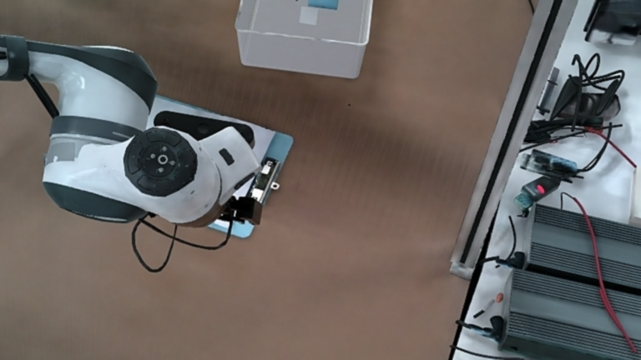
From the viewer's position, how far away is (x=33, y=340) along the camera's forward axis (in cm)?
126.0

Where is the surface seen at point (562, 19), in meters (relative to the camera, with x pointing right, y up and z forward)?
(0.263, 0.175, 0.920)

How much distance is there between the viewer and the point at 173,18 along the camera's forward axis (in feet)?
5.432

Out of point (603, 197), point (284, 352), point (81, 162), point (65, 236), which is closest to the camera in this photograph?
point (81, 162)

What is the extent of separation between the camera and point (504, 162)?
113.7 cm

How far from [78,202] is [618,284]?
84.6 cm

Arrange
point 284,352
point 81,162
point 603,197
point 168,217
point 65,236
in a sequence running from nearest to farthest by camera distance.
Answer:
point 81,162
point 168,217
point 284,352
point 65,236
point 603,197

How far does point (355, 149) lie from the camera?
58.89 inches

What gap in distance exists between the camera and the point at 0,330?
1.266 m

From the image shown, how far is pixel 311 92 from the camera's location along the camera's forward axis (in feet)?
5.140

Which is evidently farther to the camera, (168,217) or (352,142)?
(352,142)

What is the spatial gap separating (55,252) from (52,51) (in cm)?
56.1

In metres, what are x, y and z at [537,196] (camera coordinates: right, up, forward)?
(0.366, -0.027, 1.427)

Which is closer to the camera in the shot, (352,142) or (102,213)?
(102,213)

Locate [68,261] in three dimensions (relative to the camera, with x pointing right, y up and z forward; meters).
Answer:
(-0.399, -0.129, 1.338)

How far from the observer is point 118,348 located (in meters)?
1.259

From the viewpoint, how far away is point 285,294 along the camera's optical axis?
4.348ft

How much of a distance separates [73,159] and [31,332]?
508 mm

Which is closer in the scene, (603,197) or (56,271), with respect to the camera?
(56,271)

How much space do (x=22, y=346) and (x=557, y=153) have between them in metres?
0.953

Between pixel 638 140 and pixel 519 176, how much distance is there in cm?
24.9

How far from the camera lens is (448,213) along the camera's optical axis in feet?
4.686

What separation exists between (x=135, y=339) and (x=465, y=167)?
0.630m
